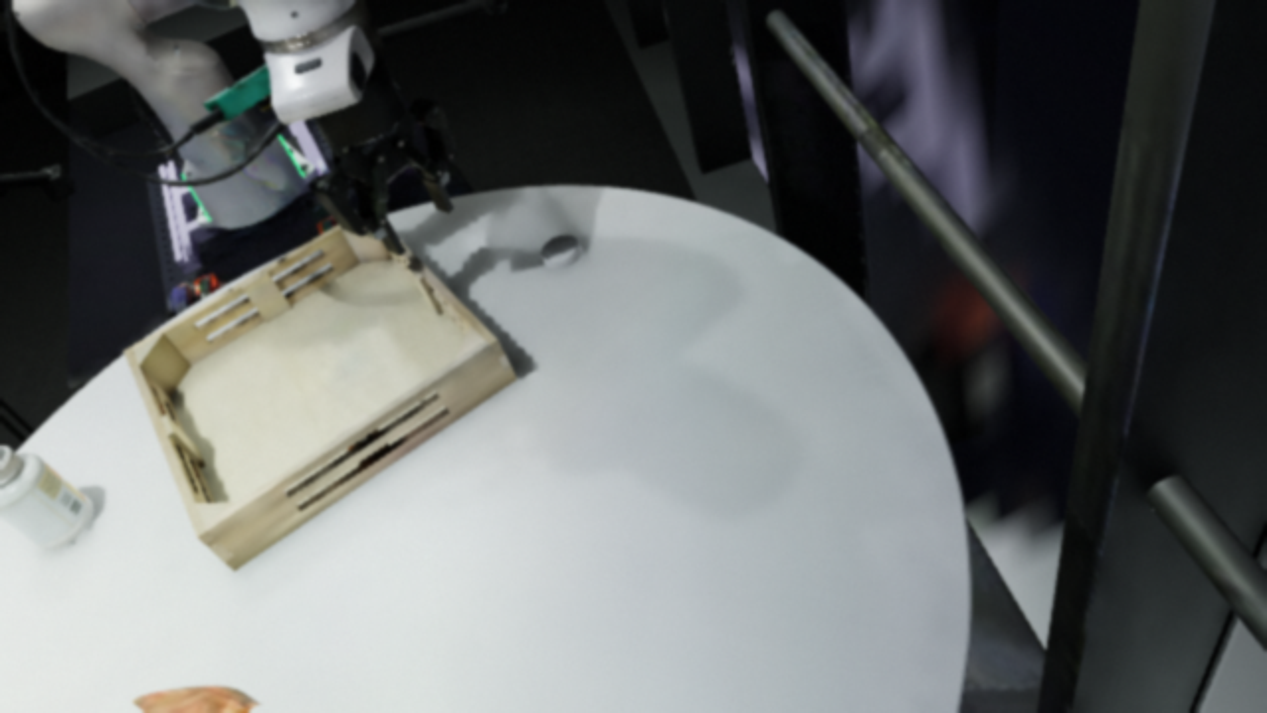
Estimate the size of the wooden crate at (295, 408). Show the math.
Physical span ≈ 28.2 cm
Edge pixels: (170, 467), (442, 283)
Span in the image = sqrt((442 - 170)^2 + (467 - 283)^2) = 328 px
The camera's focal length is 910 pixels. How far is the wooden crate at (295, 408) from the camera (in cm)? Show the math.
Distance = focal length * physical span / span in the image = 910 * 28.2 / 328 = 78.2 cm
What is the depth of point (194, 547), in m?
0.778
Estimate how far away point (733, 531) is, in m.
0.660
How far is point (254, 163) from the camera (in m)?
1.278
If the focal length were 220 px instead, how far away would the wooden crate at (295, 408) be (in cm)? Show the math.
Distance = focal length * physical span / span in the image = 220 * 28.2 / 328 = 18.9 cm
